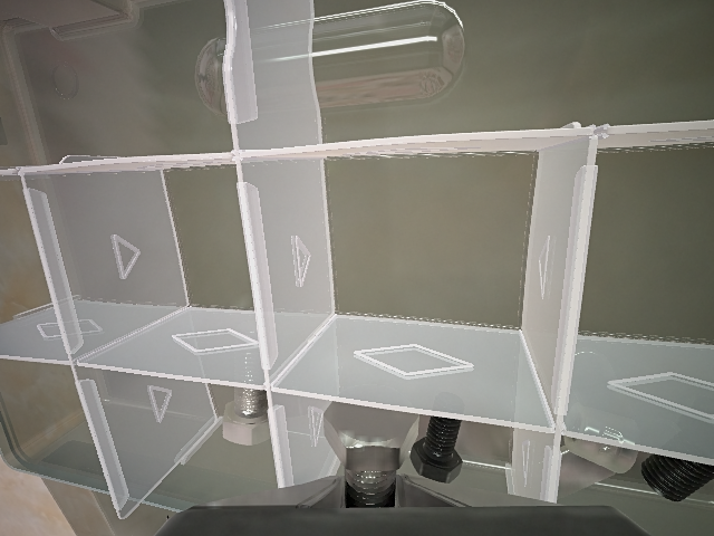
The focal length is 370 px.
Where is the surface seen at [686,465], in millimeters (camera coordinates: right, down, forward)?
(106, 63, 118)

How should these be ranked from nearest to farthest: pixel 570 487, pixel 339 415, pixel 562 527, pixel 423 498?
pixel 562 527 < pixel 423 498 < pixel 339 415 < pixel 570 487

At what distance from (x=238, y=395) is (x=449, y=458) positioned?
90 mm

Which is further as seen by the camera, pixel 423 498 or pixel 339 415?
pixel 339 415

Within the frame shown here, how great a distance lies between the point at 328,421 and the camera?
100 mm

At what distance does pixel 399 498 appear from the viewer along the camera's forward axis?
0.11 m

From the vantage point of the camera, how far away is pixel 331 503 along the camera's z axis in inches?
3.25

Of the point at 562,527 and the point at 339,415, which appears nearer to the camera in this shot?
the point at 562,527

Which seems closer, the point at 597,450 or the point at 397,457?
the point at 397,457

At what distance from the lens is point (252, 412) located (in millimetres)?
158

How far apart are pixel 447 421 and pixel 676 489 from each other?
0.246ft

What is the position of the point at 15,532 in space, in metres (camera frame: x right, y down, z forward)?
(-0.270, 0.208, 0.291)

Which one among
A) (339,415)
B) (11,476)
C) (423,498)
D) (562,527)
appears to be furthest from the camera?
(11,476)

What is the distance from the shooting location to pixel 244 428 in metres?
0.15

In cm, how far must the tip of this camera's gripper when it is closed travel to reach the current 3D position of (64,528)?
28.6

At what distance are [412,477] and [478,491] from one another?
0.03 metres

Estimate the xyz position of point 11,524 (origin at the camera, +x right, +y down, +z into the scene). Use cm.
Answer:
(-27.1, 20.1, 28.9)

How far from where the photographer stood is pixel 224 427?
6.15 inches

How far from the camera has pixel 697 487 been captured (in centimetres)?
12.0

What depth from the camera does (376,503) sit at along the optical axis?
10.5 cm

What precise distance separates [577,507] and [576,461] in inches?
3.55

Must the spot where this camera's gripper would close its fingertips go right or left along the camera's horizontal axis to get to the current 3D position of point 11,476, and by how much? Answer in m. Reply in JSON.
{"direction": "left", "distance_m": 0.256}

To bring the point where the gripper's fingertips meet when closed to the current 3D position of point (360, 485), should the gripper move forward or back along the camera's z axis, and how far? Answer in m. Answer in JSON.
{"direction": "back", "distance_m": 0.019}

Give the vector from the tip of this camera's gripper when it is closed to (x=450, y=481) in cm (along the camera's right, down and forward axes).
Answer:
(3.2, 0.5, 1.9)

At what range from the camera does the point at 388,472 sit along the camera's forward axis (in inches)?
4.11

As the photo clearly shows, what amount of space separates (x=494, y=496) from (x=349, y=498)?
54mm

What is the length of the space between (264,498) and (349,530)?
0.02 meters
